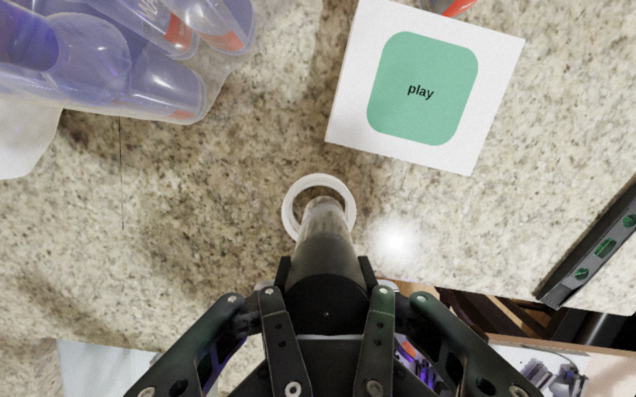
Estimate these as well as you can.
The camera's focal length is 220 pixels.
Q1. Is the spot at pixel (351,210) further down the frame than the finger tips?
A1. No.

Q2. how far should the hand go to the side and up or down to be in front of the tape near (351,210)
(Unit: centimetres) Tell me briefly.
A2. Correction is 3.9 cm to the right and 0.6 cm up.

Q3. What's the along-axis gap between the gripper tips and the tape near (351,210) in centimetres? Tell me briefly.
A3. 12.4 cm along the approach axis.

